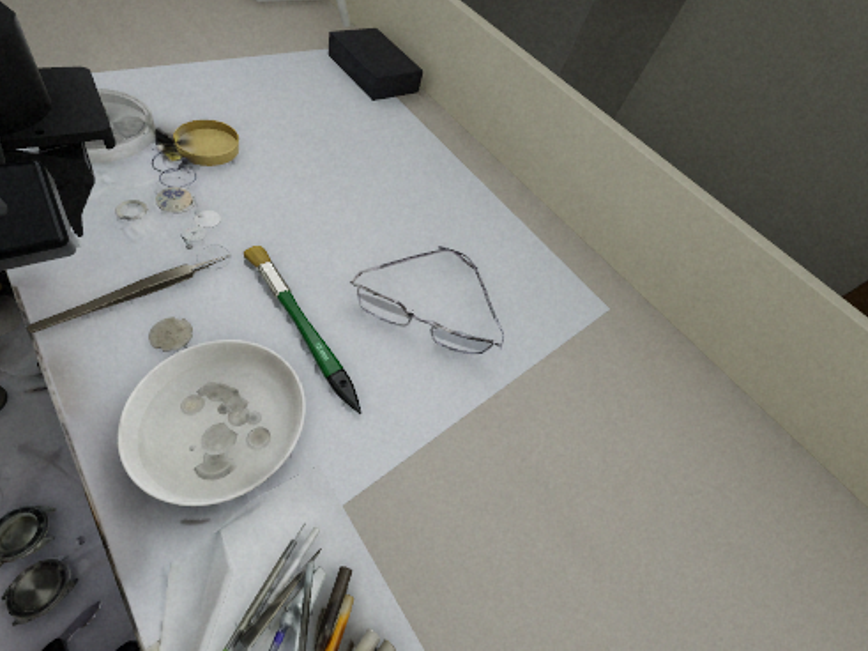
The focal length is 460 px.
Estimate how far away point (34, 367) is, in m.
0.458
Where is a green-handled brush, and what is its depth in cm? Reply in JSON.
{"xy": [283, 296], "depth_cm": 36.9}
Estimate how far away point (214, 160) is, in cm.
44.4
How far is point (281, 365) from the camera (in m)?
0.321
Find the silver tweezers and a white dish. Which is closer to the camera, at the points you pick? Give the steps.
Silver tweezers: at (124, 294), depth ~ 33.8 cm
White dish: at (200, 448), depth ~ 28.6 cm
Comparison: 28.6 < 33.8
Answer: white dish
